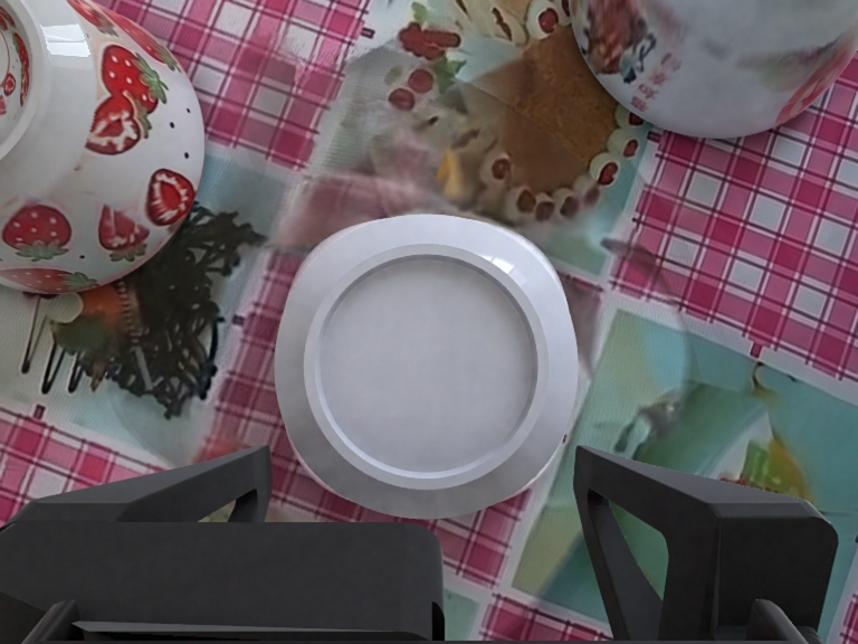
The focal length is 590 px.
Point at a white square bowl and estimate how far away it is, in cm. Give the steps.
Location: (465, 323)
Opposite edges: (274, 366), (578, 366)
Apparent span = 578 − 274 = 304 px
Actual span ≈ 8.8 cm
Distance from the camera = focal length × actual span ÷ apparent span = 590 × 8.8 ÷ 304 = 17.1 cm
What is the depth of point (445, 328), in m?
0.167
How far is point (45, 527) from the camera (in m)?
0.092
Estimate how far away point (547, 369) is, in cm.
16.4
